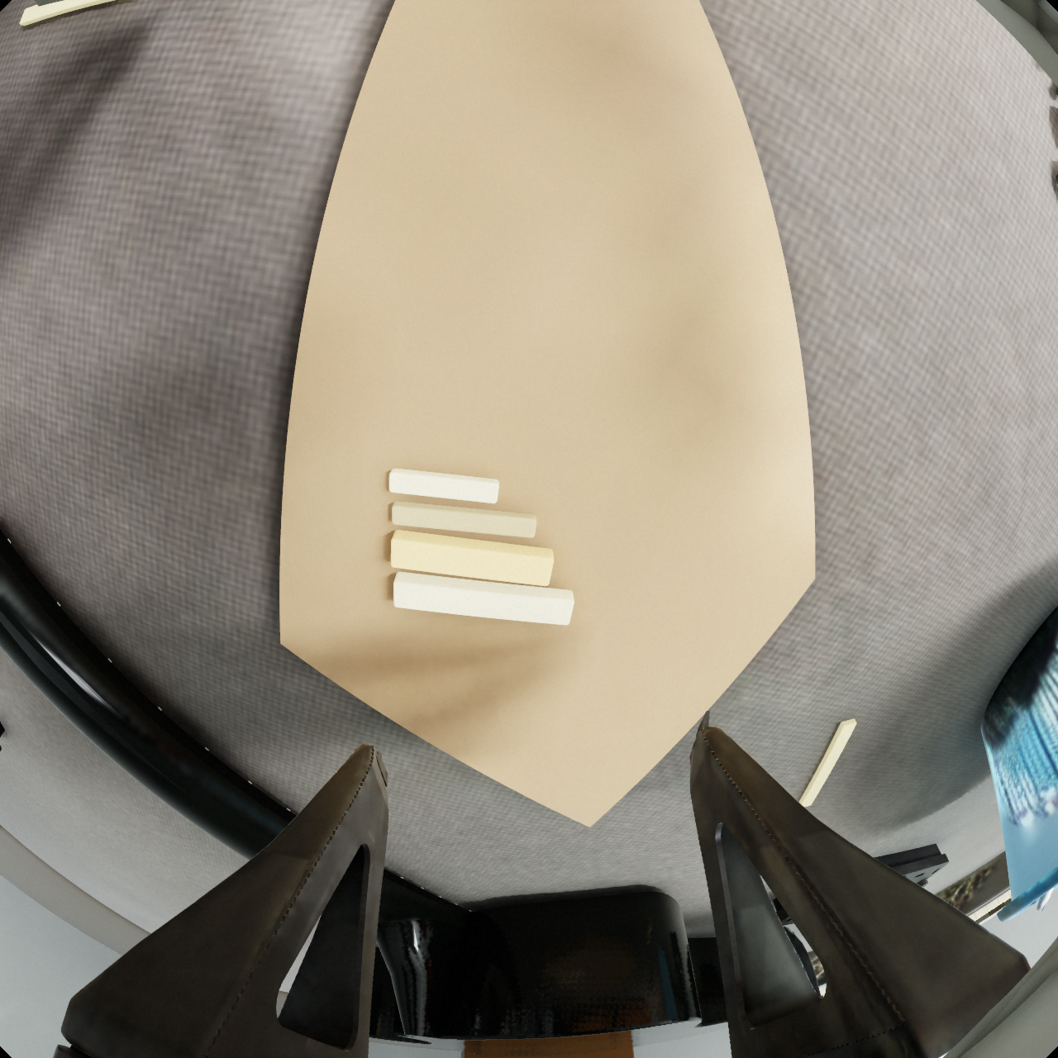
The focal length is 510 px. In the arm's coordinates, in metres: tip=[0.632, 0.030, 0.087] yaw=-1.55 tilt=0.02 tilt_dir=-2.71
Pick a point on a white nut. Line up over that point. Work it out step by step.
White nut: at (512, 603)
Where the gripper would land: (533, 621)
Offset right in the image ~ -0.005 m
Offset up in the image ~ 0.010 m
Image right, in the arm's axes = (cos(yaw), sin(yaw)) = (cos(-1.55), sin(-1.55)) = (0.021, -1.000)
Image up, in the arm's axes = (-sin(yaw), cos(yaw)) = (1.000, 0.021)
Move = offset right * image right + offset up * image up = -0.005 * (0.021, -1.000) + 0.010 * (1.000, 0.021) = (0.010, 0.005) m
New position = tip + move = (0.632, 0.030) + (0.010, 0.005) = (0.642, 0.035) m
Length of the move = sqrt(0.010**2 + 0.005**2) = 0.011 m
Lined up already (within 0.02 m)? 0.011 < 0.02, so yes
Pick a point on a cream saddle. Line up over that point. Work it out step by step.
Cream saddle: at (844, 734)
Where the gripper would land: (533, 621)
Offset right in the image ~ 0.140 m
Offset up in the image ~ -0.090 m
Image right, in the arm's axes = (cos(yaw), sin(yaw)) = (cos(-1.55), sin(-1.55)) = (0.021, -1.000)
Image up, in the arm's axes = (-sin(yaw), cos(yaw)) = (1.000, 0.021)
Move = offset right * image right + offset up * image up = 0.140 * (0.021, -1.000) + (-0.090) * (1.000, 0.021) = (-0.087, -0.142) m
New position = tip + move = (0.632, 0.030) + (-0.087, -0.142) = (0.545, -0.112) m
Length of the move = sqrt((-0.087)**2 + (-0.142)**2) = 0.167 m
Lined up already (within 0.02 m)? 0.167 >= 0.02, so no
